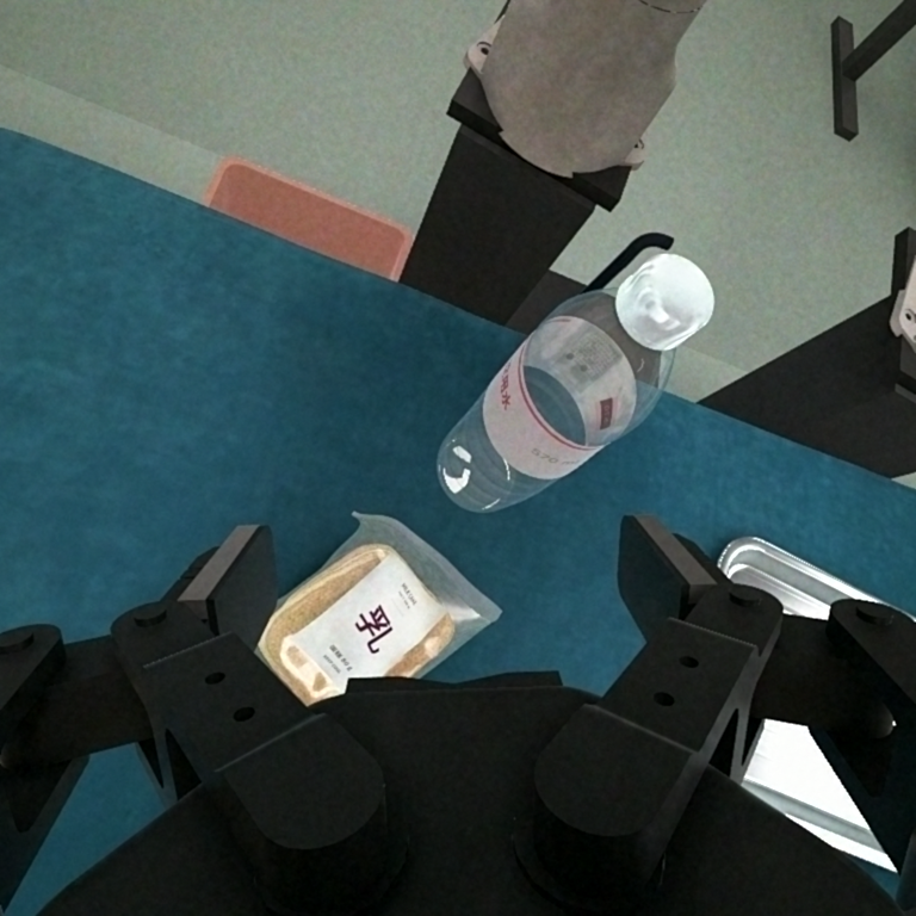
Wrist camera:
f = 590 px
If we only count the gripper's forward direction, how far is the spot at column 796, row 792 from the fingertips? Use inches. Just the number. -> 7.5
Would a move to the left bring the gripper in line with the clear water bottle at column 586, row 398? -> Nope.
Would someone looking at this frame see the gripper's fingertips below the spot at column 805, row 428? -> Yep.
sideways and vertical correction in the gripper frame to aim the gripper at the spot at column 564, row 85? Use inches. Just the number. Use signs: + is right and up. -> [+3.9, +8.2]
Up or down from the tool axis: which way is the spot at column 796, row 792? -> down
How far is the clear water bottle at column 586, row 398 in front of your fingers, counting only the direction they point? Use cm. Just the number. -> 10.2
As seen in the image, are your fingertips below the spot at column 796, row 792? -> Nope.
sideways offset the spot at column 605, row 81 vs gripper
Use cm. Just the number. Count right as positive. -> +12.7
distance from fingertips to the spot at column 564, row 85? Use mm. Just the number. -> 447
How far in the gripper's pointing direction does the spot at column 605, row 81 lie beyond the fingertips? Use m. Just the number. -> 0.372
